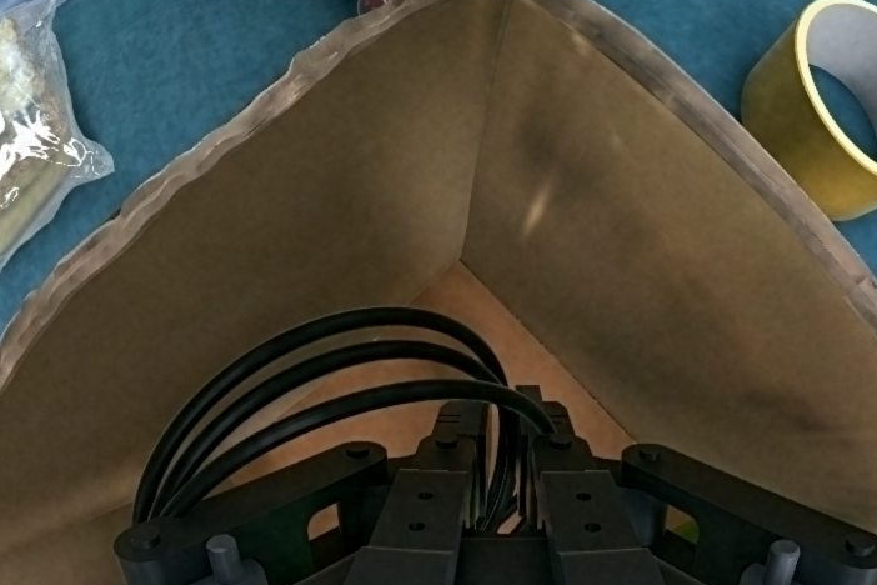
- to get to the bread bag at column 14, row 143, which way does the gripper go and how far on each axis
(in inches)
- Left: 7.4 inches, up: 3.6 inches, forward: 0.7 inches
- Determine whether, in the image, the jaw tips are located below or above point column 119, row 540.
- Above
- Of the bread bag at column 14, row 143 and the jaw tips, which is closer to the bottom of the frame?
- The jaw tips
